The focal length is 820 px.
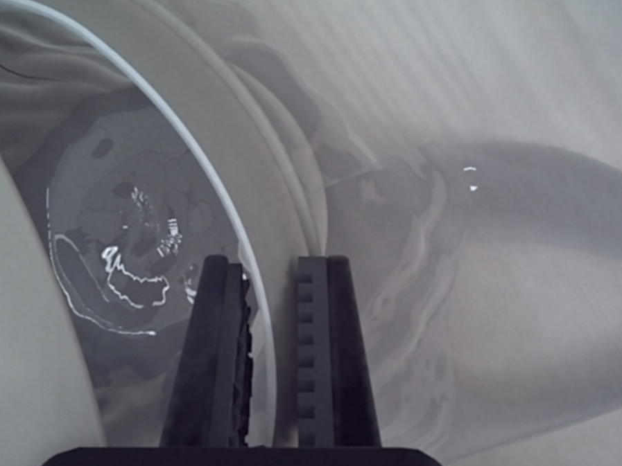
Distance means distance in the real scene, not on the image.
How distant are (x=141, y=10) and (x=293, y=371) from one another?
0.06 m

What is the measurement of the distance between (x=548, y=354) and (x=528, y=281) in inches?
1.02

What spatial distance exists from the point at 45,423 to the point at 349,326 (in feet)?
0.16

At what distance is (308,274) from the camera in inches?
4.51

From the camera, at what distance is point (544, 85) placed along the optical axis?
265 millimetres

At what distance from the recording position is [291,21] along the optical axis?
10.61 inches

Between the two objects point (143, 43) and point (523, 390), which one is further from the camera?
point (523, 390)

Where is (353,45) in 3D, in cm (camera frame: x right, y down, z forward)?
(1.4, -6.1, 26.9)

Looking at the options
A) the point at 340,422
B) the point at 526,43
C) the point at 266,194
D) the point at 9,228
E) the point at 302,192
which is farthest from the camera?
the point at 526,43

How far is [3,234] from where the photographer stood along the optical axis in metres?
0.07

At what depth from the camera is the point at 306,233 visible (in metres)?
0.14

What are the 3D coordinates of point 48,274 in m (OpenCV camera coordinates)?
(-0.021, 0.003, 0.066)

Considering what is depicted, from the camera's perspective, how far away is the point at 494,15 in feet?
0.86

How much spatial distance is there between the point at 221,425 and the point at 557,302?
0.20 m

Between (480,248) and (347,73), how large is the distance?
0.07 m

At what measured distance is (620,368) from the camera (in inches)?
10.85

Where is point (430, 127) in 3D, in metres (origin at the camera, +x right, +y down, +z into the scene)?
(0.039, -0.035, 0.270)

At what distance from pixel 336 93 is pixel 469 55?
0.04 meters

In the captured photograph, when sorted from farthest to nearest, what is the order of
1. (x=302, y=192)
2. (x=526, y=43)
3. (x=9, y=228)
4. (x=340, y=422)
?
(x=526, y=43)
(x=302, y=192)
(x=340, y=422)
(x=9, y=228)

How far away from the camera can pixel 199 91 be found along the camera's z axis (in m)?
0.11

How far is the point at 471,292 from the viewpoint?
10.90 inches

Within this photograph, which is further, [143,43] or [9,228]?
[143,43]

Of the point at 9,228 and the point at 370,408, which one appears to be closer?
the point at 9,228
